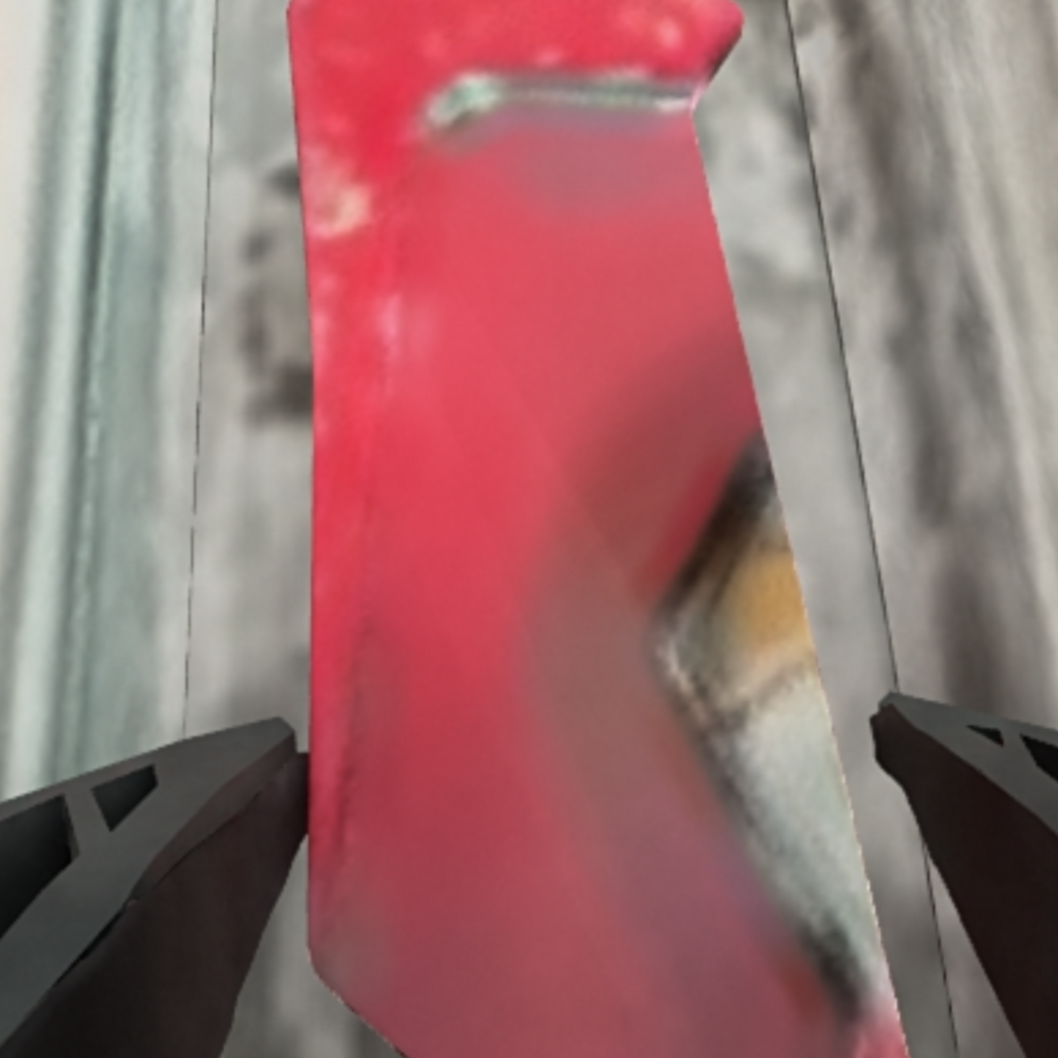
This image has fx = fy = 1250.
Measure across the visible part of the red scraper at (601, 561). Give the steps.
Actual size ≈ 4.8 cm
Edges: (311, 612), (787, 529)
Size in pixels = √((787 − 311)² + (612 − 529)²) = 483 px
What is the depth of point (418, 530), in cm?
12.4
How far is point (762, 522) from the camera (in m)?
0.128
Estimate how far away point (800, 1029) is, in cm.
11.1
